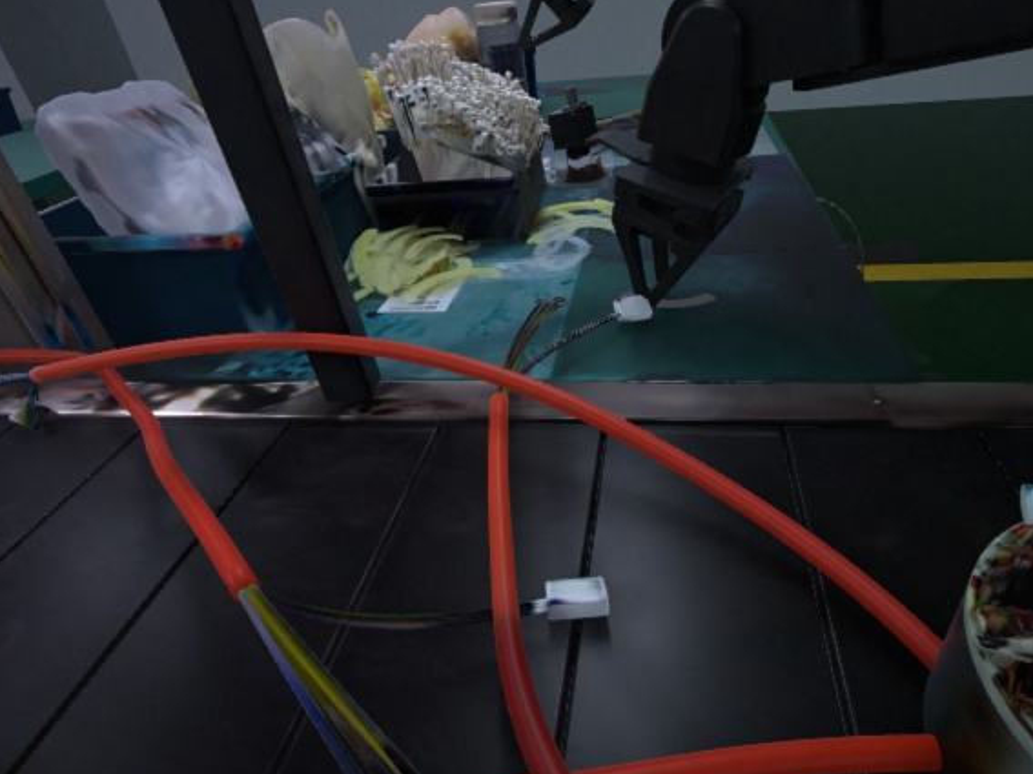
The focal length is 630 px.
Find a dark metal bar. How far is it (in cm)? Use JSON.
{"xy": [317, 277], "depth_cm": 36.6}
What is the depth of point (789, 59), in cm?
33.3
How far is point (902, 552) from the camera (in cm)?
28.0
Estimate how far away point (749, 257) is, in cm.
55.1
